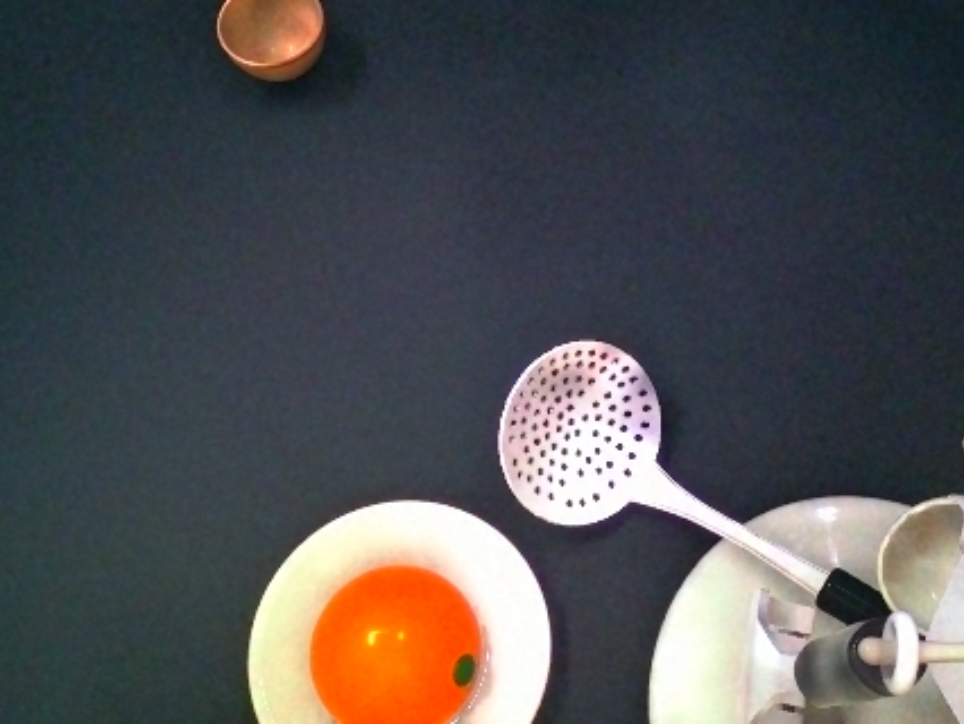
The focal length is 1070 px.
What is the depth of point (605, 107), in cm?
43.8
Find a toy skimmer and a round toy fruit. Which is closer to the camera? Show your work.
Toy skimmer: at (646, 487), depth: about 37.3 cm
Round toy fruit: at (415, 632), depth: about 33.7 cm
Comparison: 33.7 < 37.3
Closer to the camera: round toy fruit
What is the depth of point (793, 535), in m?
0.363
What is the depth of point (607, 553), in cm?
37.5
